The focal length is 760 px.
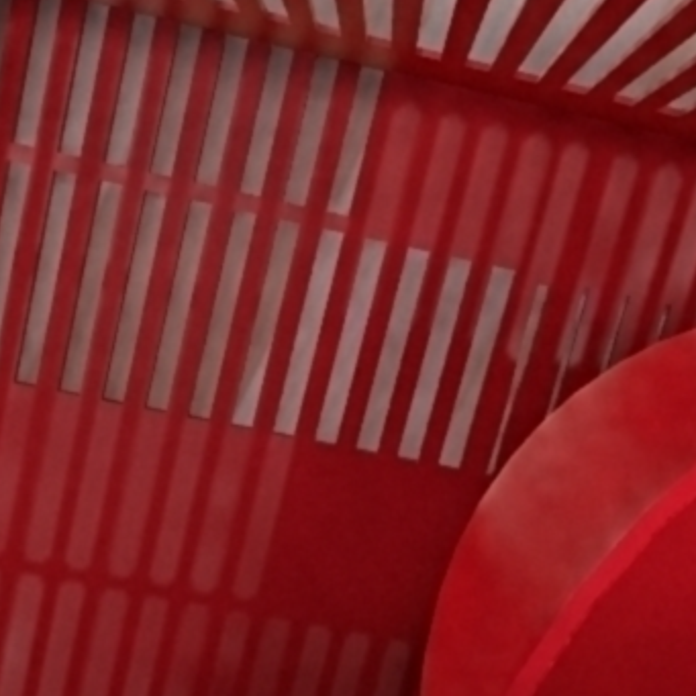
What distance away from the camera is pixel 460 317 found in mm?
133

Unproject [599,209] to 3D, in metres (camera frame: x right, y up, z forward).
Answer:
(0.044, 0.024, 0.126)

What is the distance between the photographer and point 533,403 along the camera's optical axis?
0.136 metres

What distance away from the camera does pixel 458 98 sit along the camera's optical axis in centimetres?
12.4

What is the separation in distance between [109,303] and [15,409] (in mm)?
26

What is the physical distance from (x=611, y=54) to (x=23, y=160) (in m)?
0.101

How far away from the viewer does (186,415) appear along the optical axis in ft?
0.464

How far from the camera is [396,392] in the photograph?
13.7 centimetres

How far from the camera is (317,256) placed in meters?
0.134

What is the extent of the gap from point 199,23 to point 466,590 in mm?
96

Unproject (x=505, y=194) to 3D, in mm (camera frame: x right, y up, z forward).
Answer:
(28, 27, 127)

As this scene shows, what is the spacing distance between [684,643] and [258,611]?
7.6cm

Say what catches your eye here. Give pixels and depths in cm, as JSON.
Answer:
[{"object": "red basket", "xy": [209, 643], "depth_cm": 15.2}]

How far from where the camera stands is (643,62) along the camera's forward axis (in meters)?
0.090

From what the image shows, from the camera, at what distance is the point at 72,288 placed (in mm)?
138
